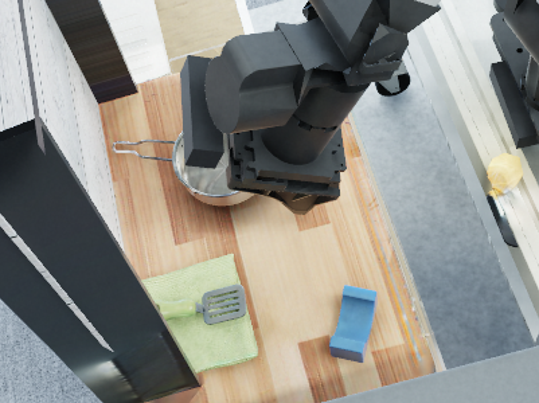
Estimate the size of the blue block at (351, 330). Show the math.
Physical size: about 6.5 cm
Edges: (345, 359), (361, 288)
Size in the image = sqrt((361 - 345)^2 + (359 - 288)^2) = 73 px
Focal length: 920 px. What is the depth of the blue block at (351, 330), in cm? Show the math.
Distance from the camera = focal length * physical size / size in the image = 920 * 6.5 / 73 = 81.9 cm
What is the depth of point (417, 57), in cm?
140.3
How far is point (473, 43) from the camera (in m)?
1.007
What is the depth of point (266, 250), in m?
0.890
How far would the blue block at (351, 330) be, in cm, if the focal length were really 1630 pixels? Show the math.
Distance from the camera = focal length * physical size / size in the image = 1630 * 6.5 / 73 = 145.1 cm
